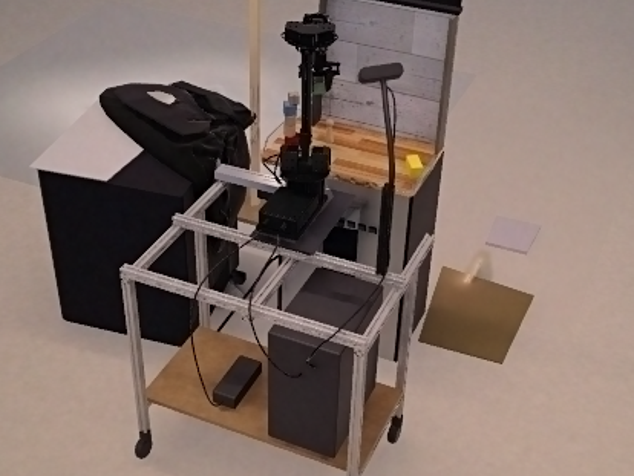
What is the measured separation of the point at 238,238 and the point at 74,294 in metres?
0.734

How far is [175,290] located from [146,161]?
1.992ft

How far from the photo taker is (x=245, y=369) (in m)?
2.247

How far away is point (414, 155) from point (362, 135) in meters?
0.190

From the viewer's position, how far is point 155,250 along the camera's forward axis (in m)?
2.078

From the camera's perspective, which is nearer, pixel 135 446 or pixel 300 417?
pixel 300 417

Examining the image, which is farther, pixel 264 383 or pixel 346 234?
pixel 346 234

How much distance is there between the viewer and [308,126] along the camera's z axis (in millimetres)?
2072

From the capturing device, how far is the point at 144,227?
2.416 m

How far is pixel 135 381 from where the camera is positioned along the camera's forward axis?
2166mm

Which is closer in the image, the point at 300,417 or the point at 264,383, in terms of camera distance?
the point at 300,417

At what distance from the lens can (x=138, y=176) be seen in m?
2.402

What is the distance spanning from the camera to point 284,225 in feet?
6.666

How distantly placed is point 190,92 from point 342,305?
37.69 inches

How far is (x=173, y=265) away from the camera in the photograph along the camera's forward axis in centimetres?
245.8

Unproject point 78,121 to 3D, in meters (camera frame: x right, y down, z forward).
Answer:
(-0.641, -0.313, 2.618)

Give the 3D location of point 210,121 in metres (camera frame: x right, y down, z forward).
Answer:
(-0.274, -0.299, 2.507)
